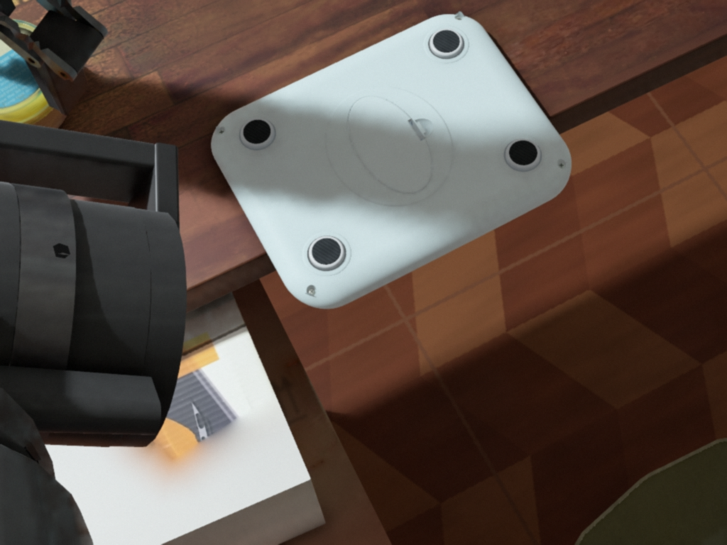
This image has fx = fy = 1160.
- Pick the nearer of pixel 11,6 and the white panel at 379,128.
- pixel 11,6
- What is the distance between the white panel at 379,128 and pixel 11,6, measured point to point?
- 20.8 centimetres
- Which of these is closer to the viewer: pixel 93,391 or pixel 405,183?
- pixel 93,391
